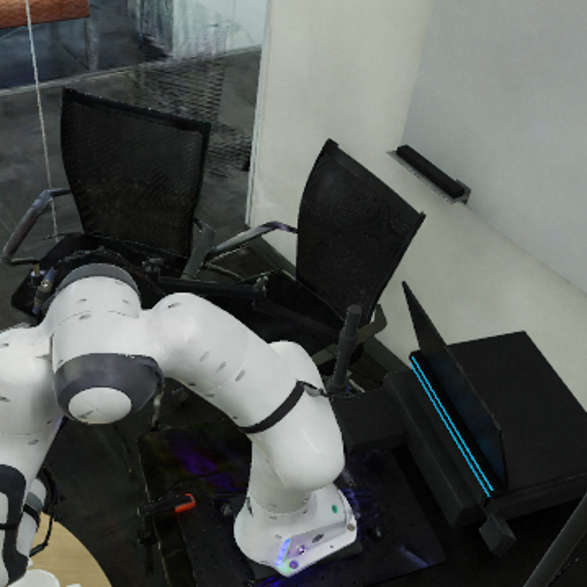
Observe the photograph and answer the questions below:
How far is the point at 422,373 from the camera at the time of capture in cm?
150.2

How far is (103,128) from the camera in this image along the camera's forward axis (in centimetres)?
233.1

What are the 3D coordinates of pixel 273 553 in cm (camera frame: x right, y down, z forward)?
(-3.3, 44.8, 125.3)

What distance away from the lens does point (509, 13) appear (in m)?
1.875

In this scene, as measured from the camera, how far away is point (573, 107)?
1818mm

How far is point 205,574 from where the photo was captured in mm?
1288

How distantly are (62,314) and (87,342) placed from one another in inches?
2.64

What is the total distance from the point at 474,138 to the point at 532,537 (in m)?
1.148

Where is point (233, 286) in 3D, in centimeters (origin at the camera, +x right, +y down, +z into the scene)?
(-12.7, -1.1, 159.8)

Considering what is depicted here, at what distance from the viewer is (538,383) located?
1.517 metres

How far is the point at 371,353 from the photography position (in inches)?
113.62

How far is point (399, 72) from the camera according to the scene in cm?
226.6

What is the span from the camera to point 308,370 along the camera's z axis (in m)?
1.118

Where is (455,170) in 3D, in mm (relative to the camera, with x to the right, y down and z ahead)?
(486, -364, 2197)

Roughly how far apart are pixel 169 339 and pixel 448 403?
733 millimetres
